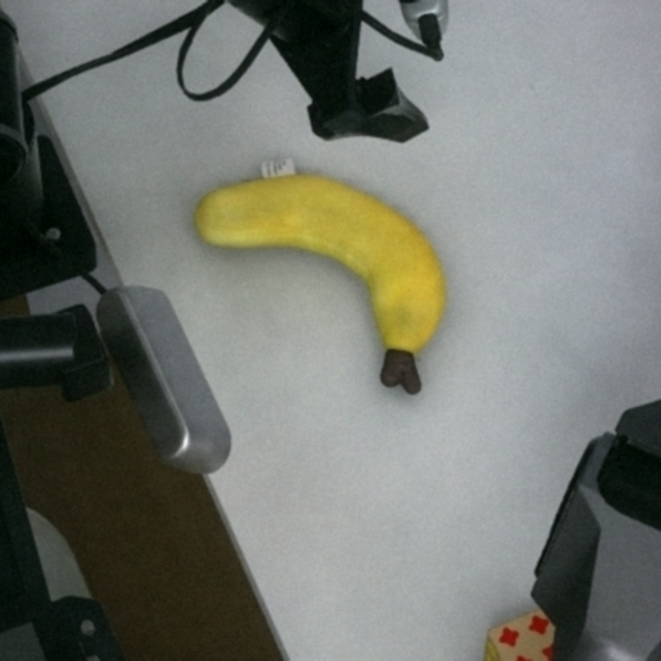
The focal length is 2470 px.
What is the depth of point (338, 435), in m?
1.51
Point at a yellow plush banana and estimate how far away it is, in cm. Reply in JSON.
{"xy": [397, 268], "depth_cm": 151.5}
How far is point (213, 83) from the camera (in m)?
1.64
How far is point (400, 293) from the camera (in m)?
1.51
